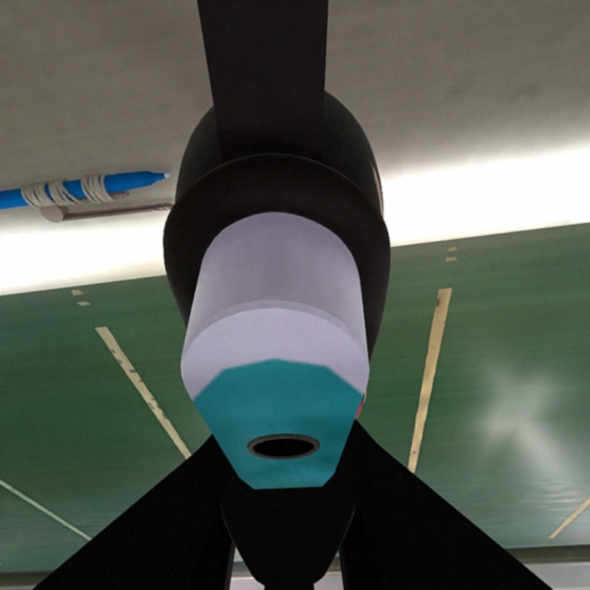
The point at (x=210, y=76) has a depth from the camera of 3.6 centimeters.
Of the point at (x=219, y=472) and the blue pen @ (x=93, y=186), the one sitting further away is the blue pen @ (x=93, y=186).
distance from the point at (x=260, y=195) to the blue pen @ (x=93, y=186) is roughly 17.8 centimeters
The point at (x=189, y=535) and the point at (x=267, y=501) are 3.6 centimeters apart.
